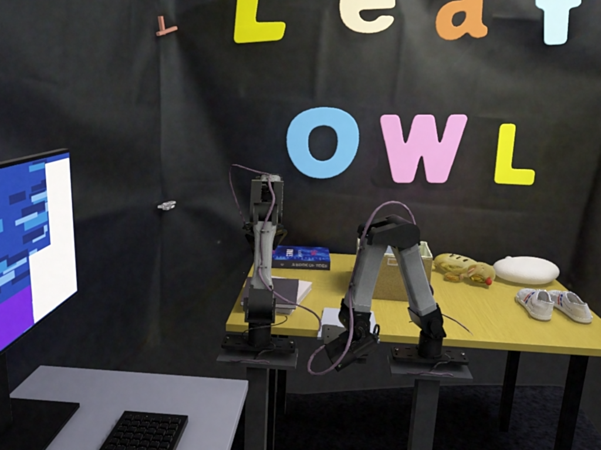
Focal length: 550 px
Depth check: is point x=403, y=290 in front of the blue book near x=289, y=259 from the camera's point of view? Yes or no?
Yes.

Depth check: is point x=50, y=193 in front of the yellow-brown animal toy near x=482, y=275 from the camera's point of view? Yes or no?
Yes.

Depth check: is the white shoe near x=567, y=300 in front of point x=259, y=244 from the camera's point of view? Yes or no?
No.

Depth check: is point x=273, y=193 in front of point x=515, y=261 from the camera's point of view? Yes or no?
Yes.

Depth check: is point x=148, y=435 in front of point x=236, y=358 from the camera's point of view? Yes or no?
Yes.

